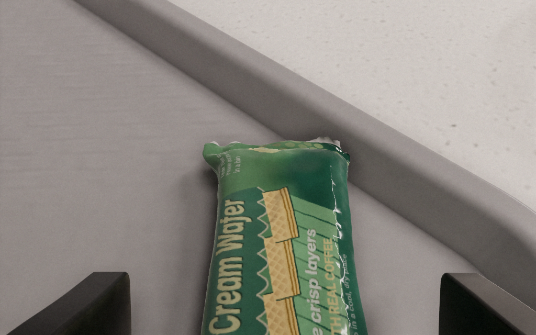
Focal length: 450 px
Input: What move do the gripper fingers need, in their own frame, to reach the green wrapped snack bar?
Output: The fingertips need to go 0.5 cm to the left, 0.9 cm up and 1.5 cm forward.
Input: Lateral offset, tool tip to the surface at (491, 134)?
Output: Maybe 8.7 cm to the right.
Input: can u tell if the surface at (461, 35) is left or right of gripper
Output: Right for the surface at (461, 35).
Input: would 30 cm of forward travel leave the gripper short of the surface at (410, 6)
(Y/N)
Output: N
Input: Tell me how far into the scene the surface at (461, 35) sits, measured from the camera.
Output: Close to 22.9 cm.
